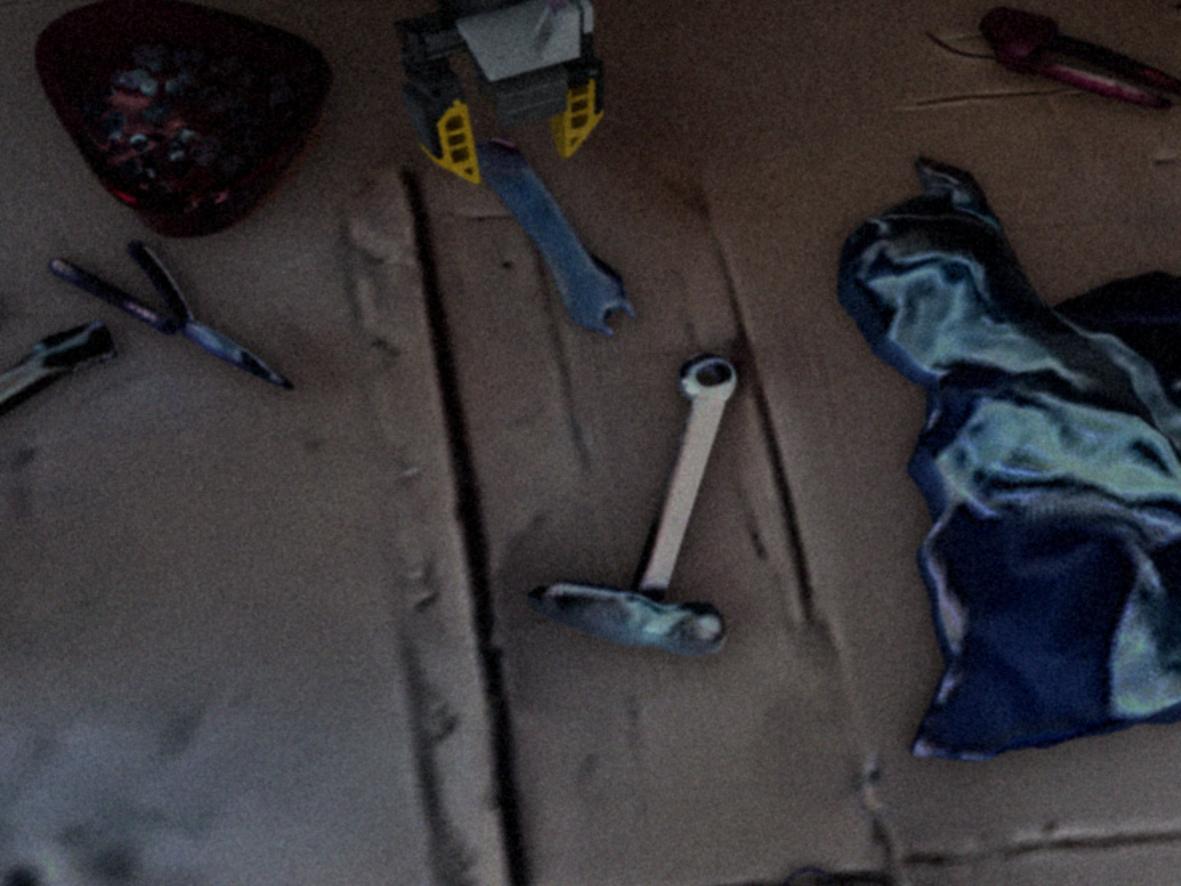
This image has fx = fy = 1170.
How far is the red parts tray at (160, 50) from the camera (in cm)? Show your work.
True span ≈ 17.7 cm
Edge pixels: (41, 85), (310, 152)
Apparent span = √((310 - 41)² + (152 - 85)²) = 277 px
Depth = focal length × true span / apparent span = 1170 × 17.7 / 277 = 74.8 cm
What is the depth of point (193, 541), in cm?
65.7
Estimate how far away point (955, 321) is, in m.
0.719
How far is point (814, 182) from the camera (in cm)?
79.8
